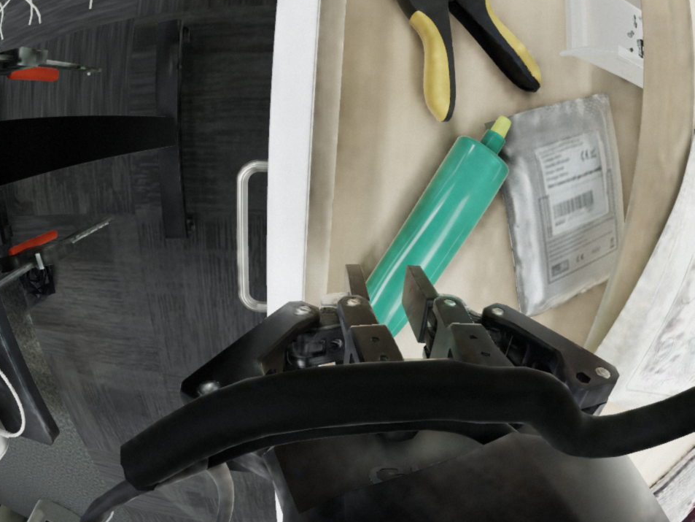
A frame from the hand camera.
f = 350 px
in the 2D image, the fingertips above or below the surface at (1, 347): above
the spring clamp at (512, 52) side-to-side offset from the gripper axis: 10.2 centimetres right
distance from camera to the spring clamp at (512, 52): 18.1 centimetres
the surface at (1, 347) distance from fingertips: 33.7 centimetres
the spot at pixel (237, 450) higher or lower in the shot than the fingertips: lower
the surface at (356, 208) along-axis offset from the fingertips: 10.0 centimetres
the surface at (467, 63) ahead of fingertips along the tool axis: 10.2 centimetres
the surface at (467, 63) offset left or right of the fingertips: 8.1 centimetres right
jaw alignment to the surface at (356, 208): 0.2 centimetres left, then 1.4 centimetres up
